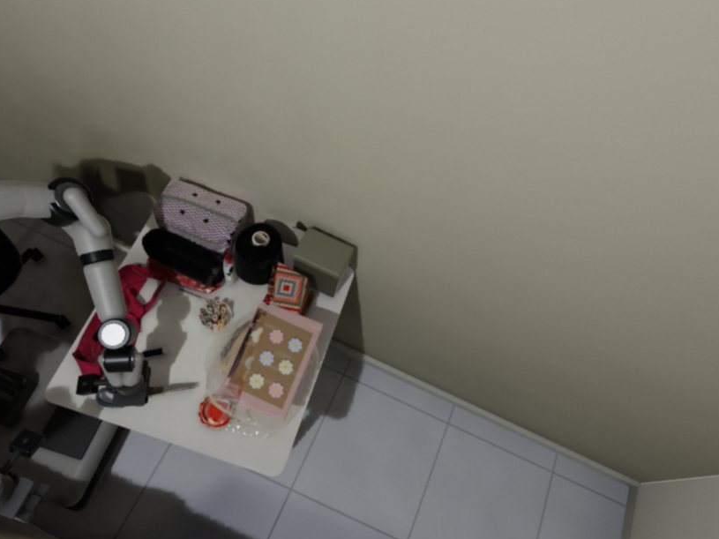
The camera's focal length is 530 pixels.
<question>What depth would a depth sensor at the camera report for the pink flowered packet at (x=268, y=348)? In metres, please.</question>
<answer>About 1.3 m.</answer>
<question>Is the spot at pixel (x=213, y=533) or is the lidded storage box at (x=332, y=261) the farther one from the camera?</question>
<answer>The spot at pixel (x=213, y=533).</answer>
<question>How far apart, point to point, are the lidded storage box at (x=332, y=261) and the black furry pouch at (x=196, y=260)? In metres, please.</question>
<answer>About 0.3 m.</answer>
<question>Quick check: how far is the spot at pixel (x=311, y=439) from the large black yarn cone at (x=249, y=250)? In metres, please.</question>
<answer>About 1.0 m.</answer>
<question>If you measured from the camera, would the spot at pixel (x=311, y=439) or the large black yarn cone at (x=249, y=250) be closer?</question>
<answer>The large black yarn cone at (x=249, y=250).</answer>
